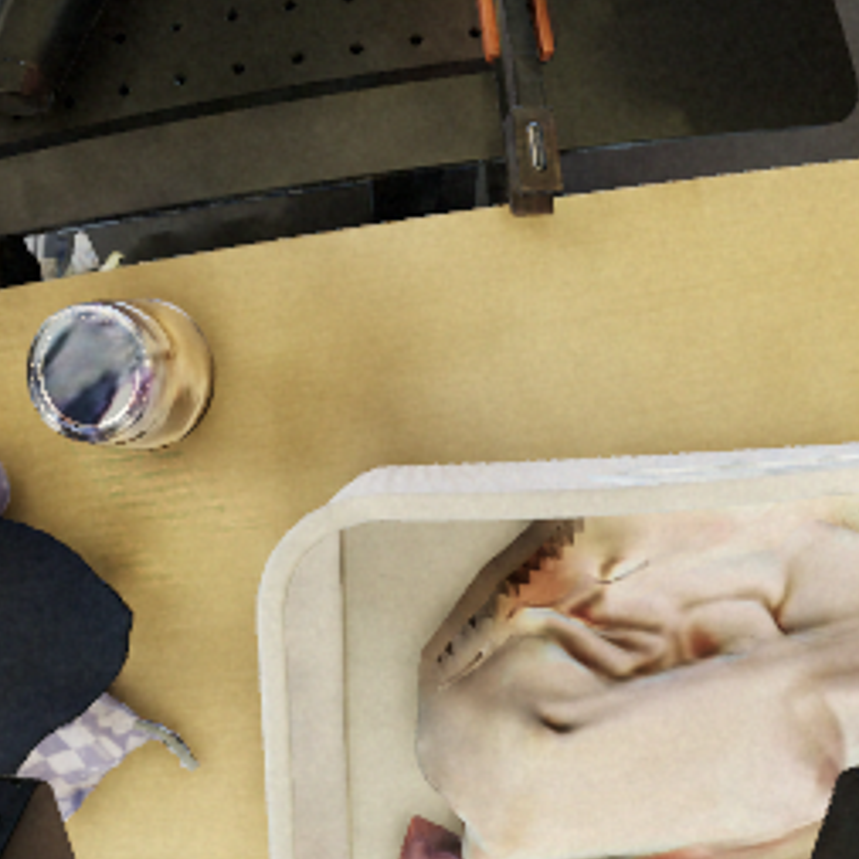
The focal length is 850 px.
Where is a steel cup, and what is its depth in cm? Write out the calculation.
Position in the image: (151, 402)
Opposite edges: (122, 299), (122, 448)
Size in pixels = 448 - 299 = 149 px
Physical size ~ 5.3 cm
Depth = focal length * physical size / size in pixels = 850 * 5.3 / 149 = 30.2 cm
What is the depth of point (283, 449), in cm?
34.6
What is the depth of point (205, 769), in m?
0.33
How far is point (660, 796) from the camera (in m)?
0.28
